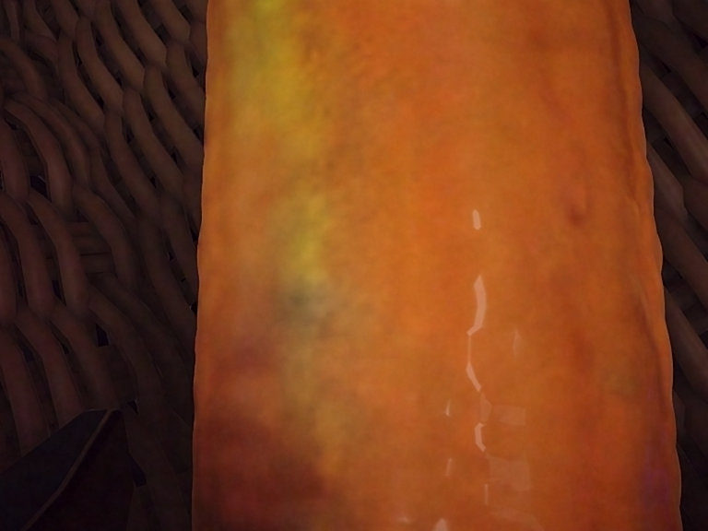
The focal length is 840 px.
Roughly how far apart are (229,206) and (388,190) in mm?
16

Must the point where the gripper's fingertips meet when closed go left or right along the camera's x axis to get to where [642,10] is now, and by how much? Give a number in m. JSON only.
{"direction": "right", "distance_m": 0.027}

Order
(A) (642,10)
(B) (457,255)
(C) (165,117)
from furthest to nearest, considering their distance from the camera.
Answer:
(C) (165,117) > (A) (642,10) > (B) (457,255)

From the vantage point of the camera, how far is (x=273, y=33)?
7.2 centimetres

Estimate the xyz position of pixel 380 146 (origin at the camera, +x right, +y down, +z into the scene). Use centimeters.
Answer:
(0.2, -0.9, 6.4)

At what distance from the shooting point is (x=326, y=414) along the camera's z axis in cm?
6.0

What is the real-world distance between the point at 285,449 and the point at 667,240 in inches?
2.33

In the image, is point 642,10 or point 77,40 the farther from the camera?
point 77,40

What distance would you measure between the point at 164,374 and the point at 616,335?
0.237ft

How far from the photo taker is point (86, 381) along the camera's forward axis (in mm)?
110

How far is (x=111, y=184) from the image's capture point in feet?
0.437

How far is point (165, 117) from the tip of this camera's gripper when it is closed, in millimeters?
74

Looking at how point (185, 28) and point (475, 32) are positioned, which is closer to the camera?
point (475, 32)

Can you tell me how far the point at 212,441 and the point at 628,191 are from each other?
40mm

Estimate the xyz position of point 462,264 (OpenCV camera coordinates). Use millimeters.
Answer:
(8, 0, 60)

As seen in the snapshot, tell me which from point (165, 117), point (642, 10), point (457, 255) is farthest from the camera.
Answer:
point (165, 117)

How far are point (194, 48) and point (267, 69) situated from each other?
6.5 cm

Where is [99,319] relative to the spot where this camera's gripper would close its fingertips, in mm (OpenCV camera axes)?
(-46, -10, 38)

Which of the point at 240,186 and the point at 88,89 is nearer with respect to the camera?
the point at 240,186

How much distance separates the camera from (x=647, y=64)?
10.9 centimetres

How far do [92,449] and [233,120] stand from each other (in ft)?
0.100

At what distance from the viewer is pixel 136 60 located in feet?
0.455

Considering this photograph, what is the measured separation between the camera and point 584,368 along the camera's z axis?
0.202 feet

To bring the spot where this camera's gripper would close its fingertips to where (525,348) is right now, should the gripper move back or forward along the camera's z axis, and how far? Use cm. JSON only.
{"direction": "back", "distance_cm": 2.1}

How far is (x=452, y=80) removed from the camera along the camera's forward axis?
65mm

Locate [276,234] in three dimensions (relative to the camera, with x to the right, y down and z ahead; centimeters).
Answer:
(-0.6, -0.2, 6.6)

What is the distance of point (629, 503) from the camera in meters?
0.061
